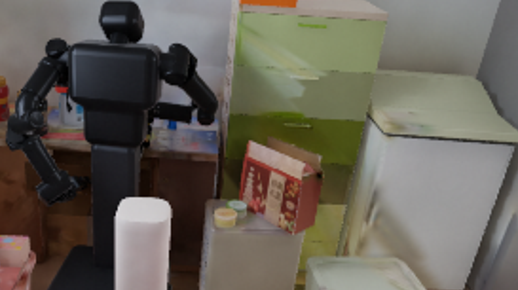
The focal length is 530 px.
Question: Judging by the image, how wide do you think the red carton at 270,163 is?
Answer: Roughly 1.1 feet

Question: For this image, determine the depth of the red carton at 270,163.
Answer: Roughly 7.2 feet

